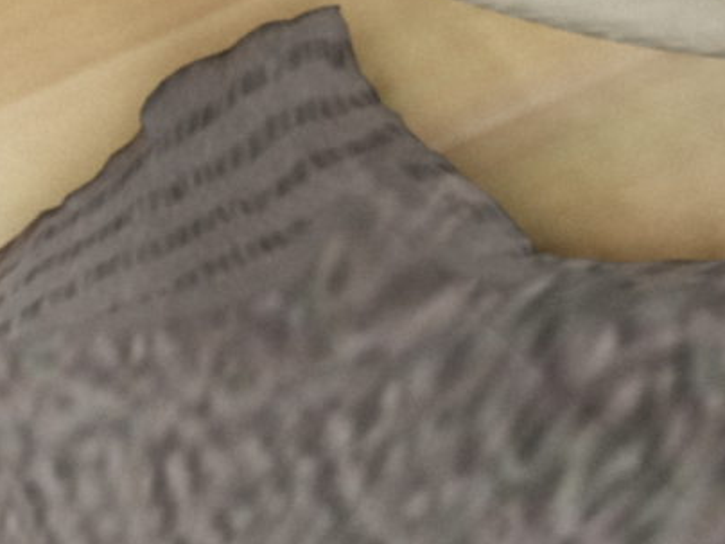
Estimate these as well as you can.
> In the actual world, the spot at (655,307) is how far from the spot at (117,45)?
approx. 7.4 cm
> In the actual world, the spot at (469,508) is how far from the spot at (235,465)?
approx. 2.5 cm
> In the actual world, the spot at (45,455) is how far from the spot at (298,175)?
approx. 4.2 cm
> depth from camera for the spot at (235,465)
approx. 17.6 cm
